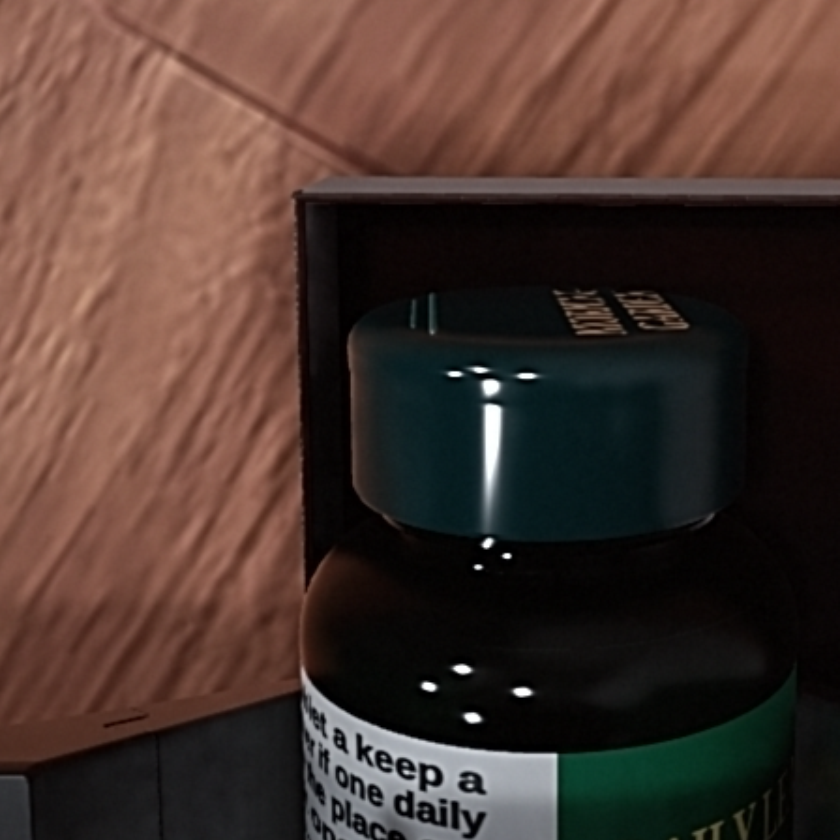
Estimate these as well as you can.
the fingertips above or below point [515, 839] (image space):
above
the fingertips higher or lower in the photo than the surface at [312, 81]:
lower
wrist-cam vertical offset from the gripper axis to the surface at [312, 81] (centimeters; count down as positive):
-7.3
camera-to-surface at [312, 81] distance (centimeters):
17.9
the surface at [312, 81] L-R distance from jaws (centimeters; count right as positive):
-3.0
